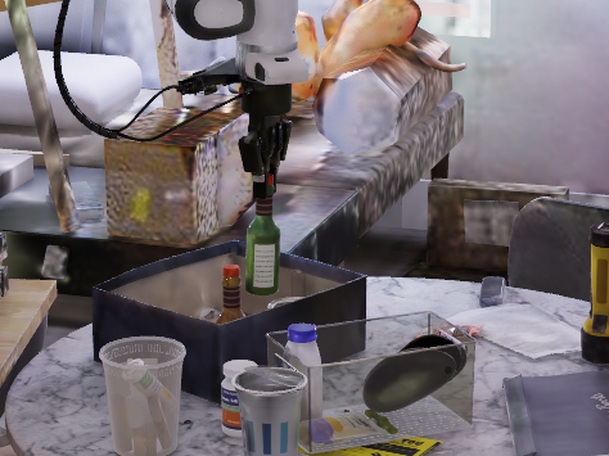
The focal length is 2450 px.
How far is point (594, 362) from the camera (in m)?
3.579
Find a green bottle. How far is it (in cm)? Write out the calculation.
Pixel: (265, 274)
Endpoints: (262, 199), (262, 295)
Span in pixels = 295 - 199 = 96 px
Physical span ~ 14.2 cm
Depth = focal length * physical span / span in pixels = 2450 * 14.2 / 96 = 362.4 cm
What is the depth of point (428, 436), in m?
3.326
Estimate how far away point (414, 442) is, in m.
3.298
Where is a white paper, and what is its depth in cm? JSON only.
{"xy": [531, 335], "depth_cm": 367.9}
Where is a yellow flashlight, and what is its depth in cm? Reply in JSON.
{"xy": [594, 343], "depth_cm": 356.8}
